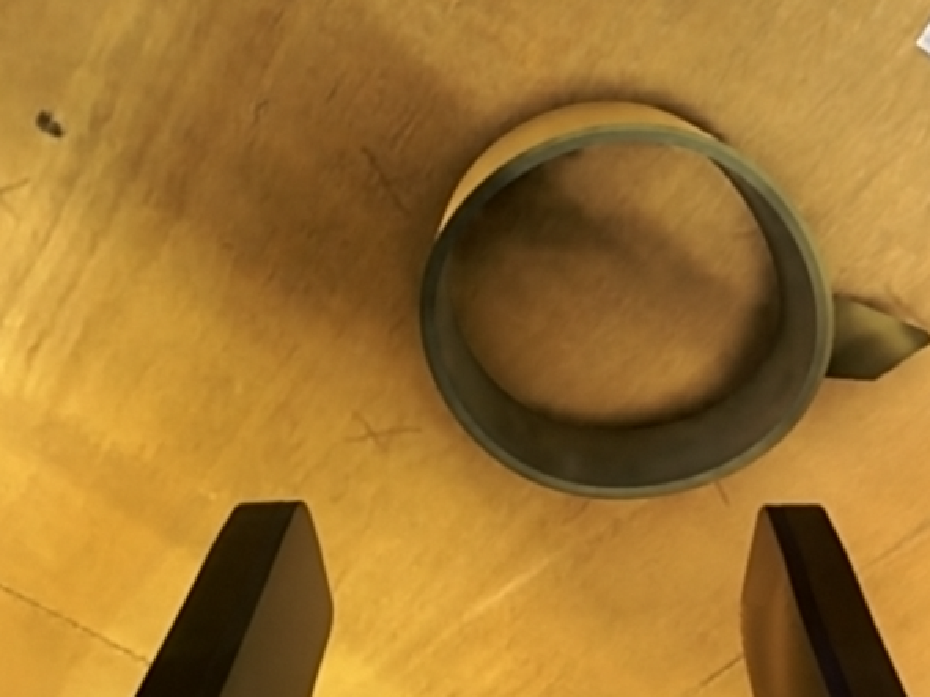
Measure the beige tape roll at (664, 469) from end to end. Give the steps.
Real span ~ 8.5 cm
Endpoints: (474, 163), (767, 451)
Span in the image = sqrt((767 - 474)**2 + (451 - 163)**2) = 411 px
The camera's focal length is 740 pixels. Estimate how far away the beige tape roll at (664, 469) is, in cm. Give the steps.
Depth = focal length * real span / span in the image = 740 * 8.5 / 411 = 15.3 cm
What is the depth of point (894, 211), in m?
0.16
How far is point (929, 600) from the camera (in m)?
0.21
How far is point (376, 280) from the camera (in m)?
0.17
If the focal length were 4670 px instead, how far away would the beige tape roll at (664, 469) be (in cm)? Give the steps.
Depth = focal length * real span / span in the image = 4670 * 8.5 / 411 = 96.6 cm
